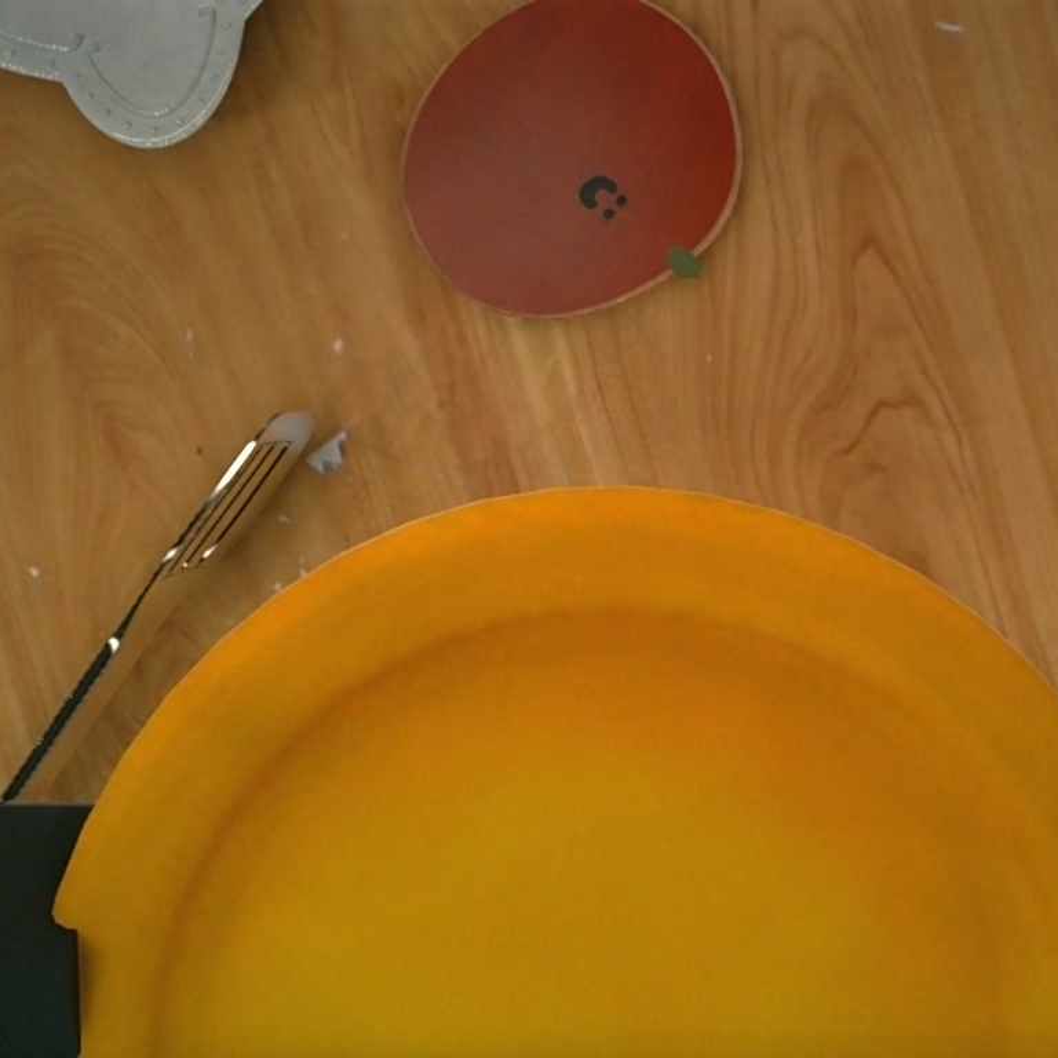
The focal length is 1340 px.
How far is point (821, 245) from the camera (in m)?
0.343
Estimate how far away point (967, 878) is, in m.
0.078
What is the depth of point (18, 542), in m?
0.363
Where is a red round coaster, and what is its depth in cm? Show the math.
Pixel: (604, 159)
Opposite edges: (399, 160), (742, 160)
Size in pixels = 742 - 399 = 343 px
Real size ≈ 8.8 cm
Distance from the camera = focal length · real size / size in pixels = 1340 · 8.8 / 343 = 34.4 cm
